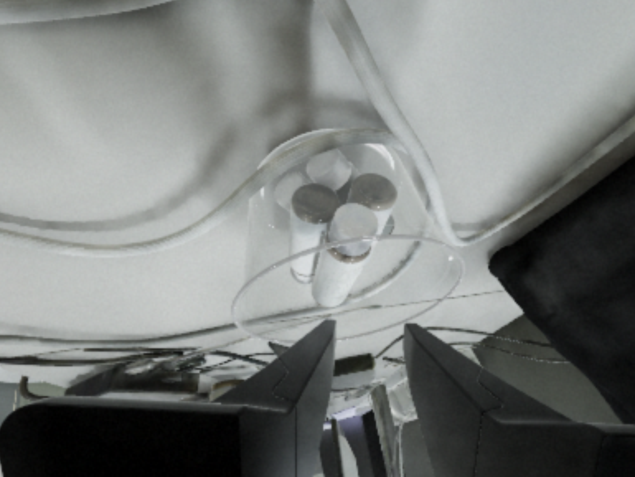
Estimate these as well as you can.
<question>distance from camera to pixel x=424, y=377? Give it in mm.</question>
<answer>77 millimetres</answer>
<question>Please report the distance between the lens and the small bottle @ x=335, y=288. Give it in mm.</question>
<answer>157 millimetres</answer>
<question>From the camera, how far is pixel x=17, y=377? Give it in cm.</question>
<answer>116.9 centimetres</answer>
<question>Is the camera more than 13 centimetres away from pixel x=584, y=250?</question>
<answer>yes</answer>
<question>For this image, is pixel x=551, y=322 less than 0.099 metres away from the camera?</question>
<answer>no</answer>
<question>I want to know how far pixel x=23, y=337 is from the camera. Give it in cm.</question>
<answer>27.9 centimetres</answer>
